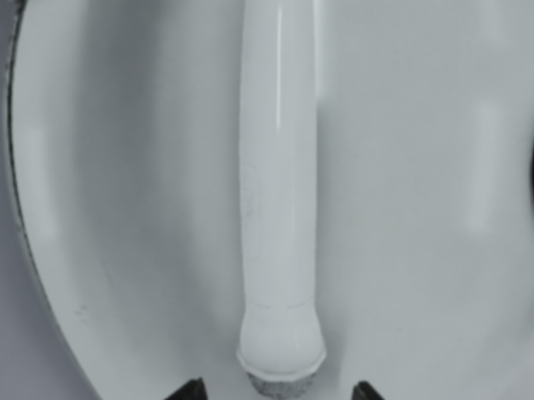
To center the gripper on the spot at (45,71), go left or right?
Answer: left
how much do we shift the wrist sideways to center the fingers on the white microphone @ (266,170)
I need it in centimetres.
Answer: 0.4 cm to the left
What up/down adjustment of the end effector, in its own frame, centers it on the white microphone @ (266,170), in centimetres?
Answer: 7.6 cm up
